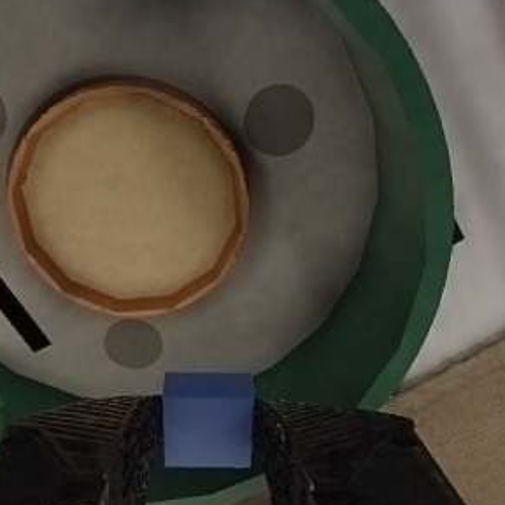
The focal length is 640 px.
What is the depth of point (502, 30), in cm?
23.4
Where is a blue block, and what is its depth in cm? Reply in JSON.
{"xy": [204, 404], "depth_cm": 16.7}
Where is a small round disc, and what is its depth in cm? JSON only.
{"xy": [153, 162], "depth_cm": 20.1}
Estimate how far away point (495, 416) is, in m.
0.31
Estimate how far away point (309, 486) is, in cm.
11.0
